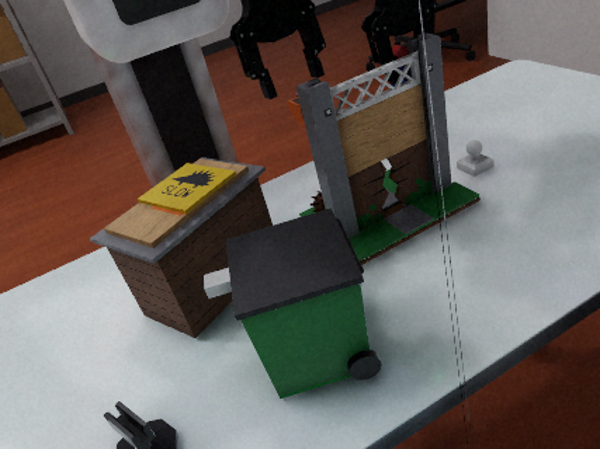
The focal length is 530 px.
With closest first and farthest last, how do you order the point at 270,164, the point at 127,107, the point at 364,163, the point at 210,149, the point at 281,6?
the point at 281,6
the point at 364,163
the point at 127,107
the point at 210,149
the point at 270,164

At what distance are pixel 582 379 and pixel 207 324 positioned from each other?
104.8 centimetres

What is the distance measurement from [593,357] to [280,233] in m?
1.132

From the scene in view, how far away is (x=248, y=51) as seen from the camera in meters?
0.532

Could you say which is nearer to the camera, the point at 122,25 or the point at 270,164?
the point at 122,25

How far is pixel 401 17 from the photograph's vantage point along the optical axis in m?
0.586

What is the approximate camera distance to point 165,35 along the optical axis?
0.740 meters

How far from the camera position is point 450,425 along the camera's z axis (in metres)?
1.228

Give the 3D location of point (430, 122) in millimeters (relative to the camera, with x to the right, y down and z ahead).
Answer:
(156, -121, 627)

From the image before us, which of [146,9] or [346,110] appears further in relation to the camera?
[146,9]

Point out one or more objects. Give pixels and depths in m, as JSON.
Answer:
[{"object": "trellis", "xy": [347, 86], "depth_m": 0.564}, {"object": "slat", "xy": [401, 119], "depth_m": 0.617}, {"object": "bin", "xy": [300, 277], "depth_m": 0.435}]

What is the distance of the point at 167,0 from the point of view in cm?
71.7

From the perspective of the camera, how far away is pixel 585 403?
119.7 centimetres

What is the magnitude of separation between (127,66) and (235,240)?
1.784 ft

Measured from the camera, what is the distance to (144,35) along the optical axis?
28.50 inches

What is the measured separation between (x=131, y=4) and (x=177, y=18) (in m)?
0.064

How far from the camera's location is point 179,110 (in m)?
0.970

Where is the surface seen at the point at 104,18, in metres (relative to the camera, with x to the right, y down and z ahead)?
(-0.256, -0.270, 0.694)
